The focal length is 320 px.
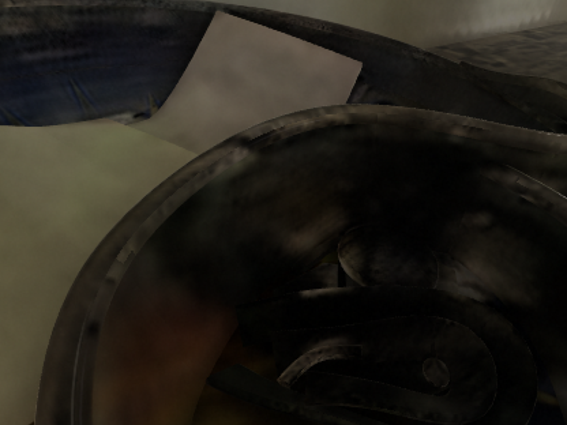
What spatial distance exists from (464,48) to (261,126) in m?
0.36

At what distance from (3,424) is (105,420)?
3.3cm

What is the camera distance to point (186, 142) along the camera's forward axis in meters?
0.15

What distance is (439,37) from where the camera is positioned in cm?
35.7

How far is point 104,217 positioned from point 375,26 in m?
0.29

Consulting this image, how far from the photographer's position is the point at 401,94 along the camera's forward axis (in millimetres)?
162

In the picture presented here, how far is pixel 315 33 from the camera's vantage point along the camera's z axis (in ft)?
0.59

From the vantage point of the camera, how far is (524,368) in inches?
2.25

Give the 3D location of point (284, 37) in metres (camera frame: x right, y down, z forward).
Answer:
(0.006, -0.075, 0.163)

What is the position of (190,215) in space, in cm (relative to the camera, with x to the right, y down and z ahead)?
(-1.7, 0.2, 7.1)

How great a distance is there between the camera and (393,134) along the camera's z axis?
0.285 feet

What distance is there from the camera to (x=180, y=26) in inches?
7.39

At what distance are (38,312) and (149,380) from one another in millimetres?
40

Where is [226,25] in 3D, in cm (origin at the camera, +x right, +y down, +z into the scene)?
(-2.0, -8.3, 17.5)

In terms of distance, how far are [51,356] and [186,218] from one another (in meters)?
0.03

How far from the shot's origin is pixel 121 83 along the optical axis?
18.2cm

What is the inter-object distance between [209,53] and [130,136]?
5.8 centimetres

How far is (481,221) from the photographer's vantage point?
8.5 cm
